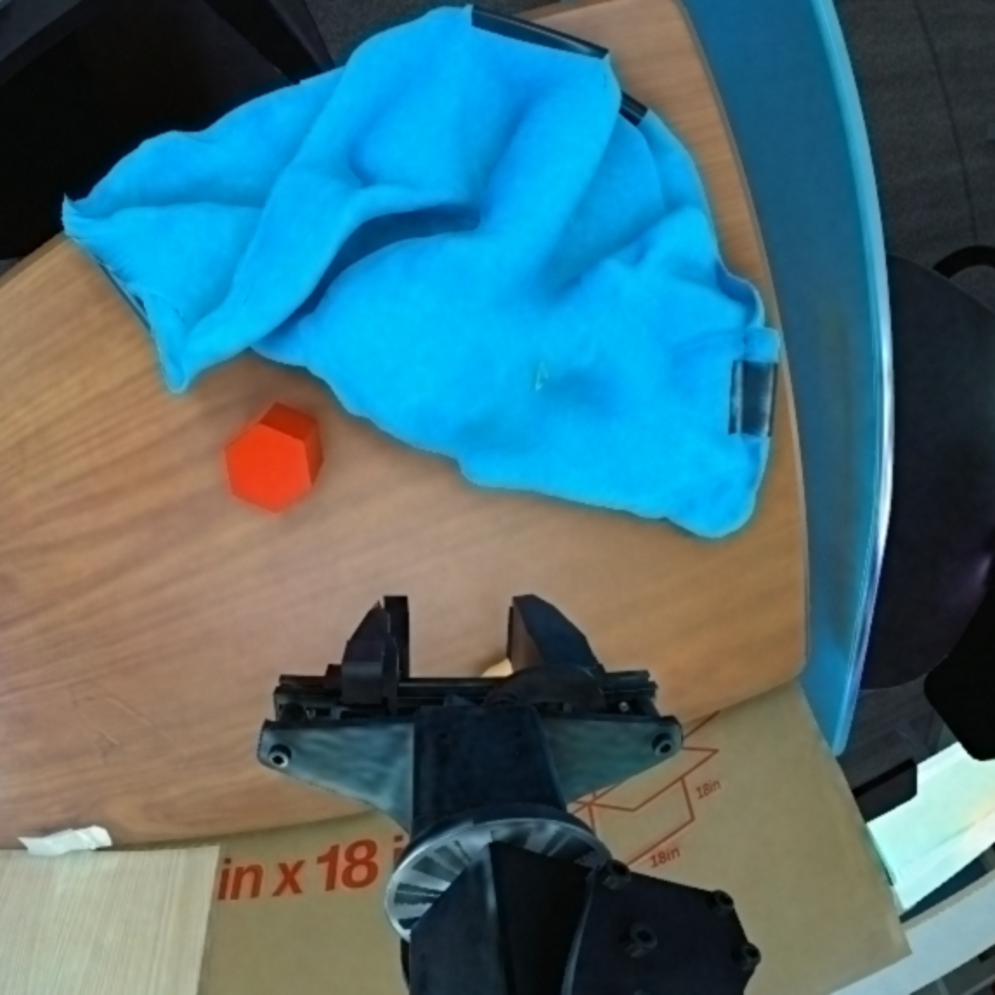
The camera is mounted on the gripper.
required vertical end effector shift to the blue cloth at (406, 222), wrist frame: up 132 mm
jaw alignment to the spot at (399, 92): left 20 mm and up 176 mm
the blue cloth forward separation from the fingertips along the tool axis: 35 mm
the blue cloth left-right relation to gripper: left
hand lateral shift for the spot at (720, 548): right 122 mm
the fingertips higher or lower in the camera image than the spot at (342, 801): higher
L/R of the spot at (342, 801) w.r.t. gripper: left
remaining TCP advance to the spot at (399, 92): 21 mm
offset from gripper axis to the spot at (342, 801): left 58 mm and down 163 mm
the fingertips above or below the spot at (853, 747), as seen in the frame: above
